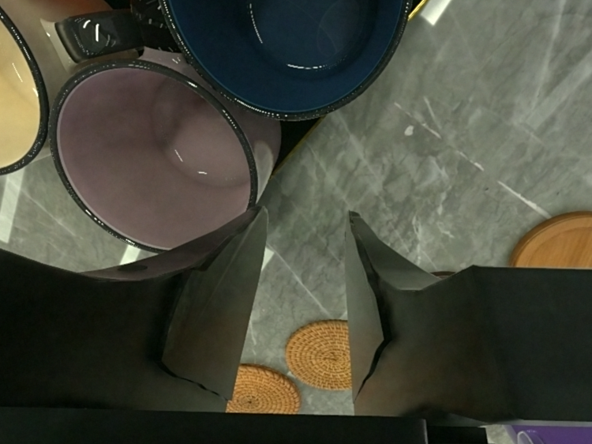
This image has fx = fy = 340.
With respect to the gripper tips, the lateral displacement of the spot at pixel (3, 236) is 10.5 in to the left.
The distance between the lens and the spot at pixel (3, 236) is 11.1 in.
